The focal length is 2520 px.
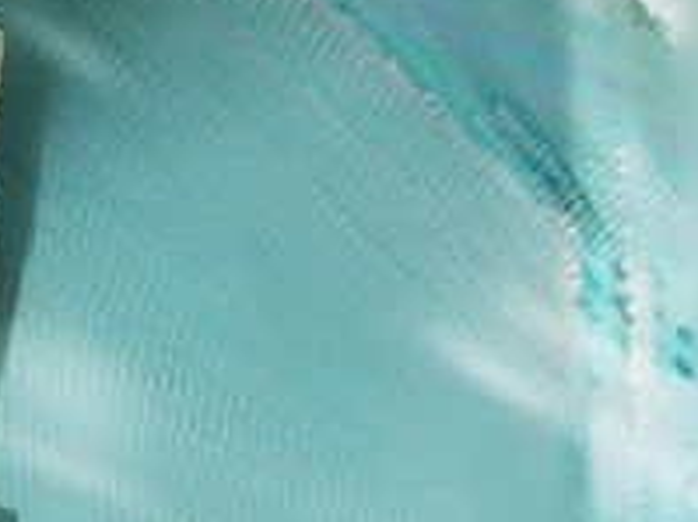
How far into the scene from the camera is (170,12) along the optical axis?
22.2 centimetres

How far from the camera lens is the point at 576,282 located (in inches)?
8.66

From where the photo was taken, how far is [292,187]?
221 millimetres

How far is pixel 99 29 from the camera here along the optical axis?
222mm

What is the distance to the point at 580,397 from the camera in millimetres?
220

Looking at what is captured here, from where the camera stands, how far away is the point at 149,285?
22.2 cm

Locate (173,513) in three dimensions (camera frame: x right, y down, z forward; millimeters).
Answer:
(-15, 22, 222)

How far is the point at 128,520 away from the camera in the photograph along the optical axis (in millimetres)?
222

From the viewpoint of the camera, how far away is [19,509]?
0.22m

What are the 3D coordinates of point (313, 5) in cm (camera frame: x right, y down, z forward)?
(-0.3, -2.2, 22.1)

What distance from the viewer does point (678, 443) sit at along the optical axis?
22.0cm
